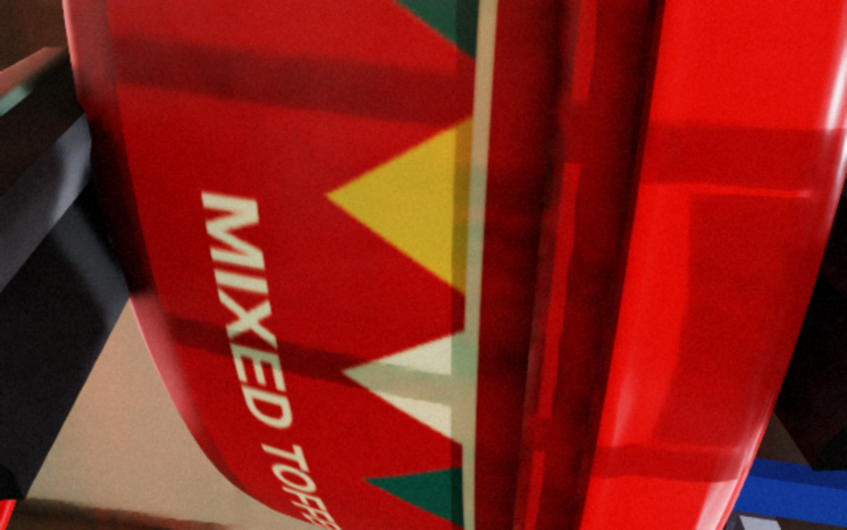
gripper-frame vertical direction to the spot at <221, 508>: Down.
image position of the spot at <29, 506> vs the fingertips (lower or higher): Lower.
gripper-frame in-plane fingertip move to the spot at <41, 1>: 14.9 centimeters left and 3.2 centimeters down.
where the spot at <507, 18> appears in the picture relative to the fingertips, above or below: Above.
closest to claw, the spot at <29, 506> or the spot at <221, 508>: The spot at <221, 508>.
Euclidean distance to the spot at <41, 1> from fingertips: 27.8 centimeters.
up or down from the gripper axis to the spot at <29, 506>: Down.
